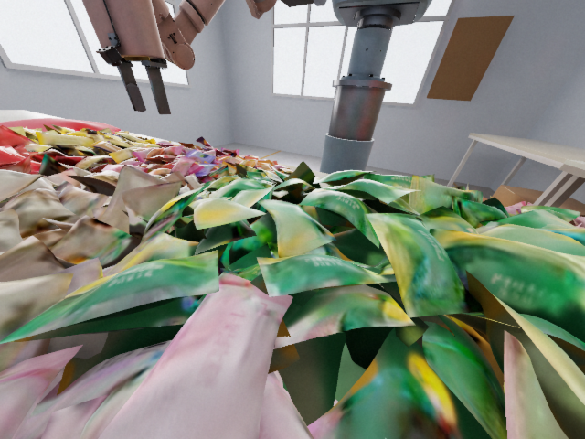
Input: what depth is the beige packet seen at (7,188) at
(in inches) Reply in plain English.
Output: The beige packet seen at (7,188) sits about 5.8 in away.
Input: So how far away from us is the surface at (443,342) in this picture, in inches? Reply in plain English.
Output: Estimated at 2.8 in.
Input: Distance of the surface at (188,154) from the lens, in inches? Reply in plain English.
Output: Depth: 16.2 in.
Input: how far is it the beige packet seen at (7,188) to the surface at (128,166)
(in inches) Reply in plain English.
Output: Straight line: 3.2 in.
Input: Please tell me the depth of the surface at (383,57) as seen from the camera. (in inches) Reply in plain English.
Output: Close to 20.3 in.
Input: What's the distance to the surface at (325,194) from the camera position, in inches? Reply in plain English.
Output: The camera is 5.9 in from the surface at (325,194).
